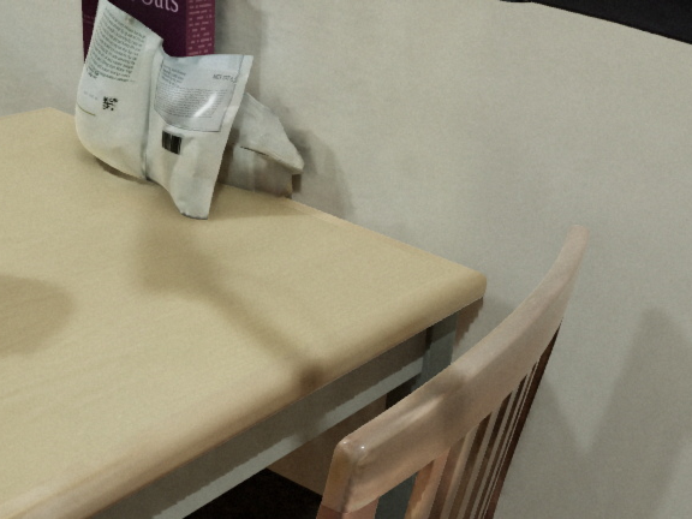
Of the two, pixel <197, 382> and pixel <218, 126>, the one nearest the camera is pixel <197, 382>.
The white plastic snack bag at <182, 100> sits 1.213 m from the camera.
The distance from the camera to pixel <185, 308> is 1.026 m.
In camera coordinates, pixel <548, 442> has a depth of 1.201 m.
